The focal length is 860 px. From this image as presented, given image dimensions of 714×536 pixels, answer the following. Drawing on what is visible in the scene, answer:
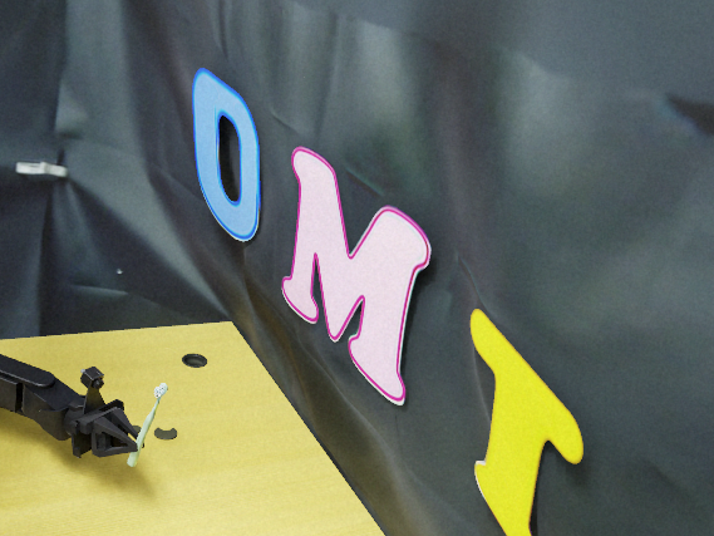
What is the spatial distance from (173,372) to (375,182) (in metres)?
0.82

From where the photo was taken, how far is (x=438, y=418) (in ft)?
4.08

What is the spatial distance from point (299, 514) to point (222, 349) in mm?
556

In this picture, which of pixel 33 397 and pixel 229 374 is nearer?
pixel 33 397

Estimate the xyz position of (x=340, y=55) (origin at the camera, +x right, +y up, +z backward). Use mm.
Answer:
(-24, 306, -1277)

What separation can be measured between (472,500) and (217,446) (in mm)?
618

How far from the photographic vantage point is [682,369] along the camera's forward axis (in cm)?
79.4

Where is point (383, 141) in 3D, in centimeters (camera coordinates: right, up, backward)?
(3.6, 17.5, -121.5)

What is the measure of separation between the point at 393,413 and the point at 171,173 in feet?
3.16

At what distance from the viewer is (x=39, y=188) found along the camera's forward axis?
6.865 feet

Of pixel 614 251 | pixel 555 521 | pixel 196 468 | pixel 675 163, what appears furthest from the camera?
pixel 196 468

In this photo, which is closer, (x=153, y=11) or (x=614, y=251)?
(x=614, y=251)

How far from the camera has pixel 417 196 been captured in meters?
1.19

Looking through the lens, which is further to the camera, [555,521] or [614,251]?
[555,521]

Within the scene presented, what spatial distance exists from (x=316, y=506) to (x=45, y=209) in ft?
3.46

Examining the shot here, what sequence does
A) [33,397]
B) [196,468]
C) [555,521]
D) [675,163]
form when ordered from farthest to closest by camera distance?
[196,468] > [33,397] > [555,521] > [675,163]

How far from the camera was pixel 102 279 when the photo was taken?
2217mm

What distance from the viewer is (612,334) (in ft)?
2.82

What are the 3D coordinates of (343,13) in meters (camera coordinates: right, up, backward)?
(-0.020, 0.359, -1.252)

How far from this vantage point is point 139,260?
216.2 centimetres

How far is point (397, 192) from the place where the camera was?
3.991 feet

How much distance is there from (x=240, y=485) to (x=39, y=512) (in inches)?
13.86

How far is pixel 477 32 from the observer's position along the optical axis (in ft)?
3.39
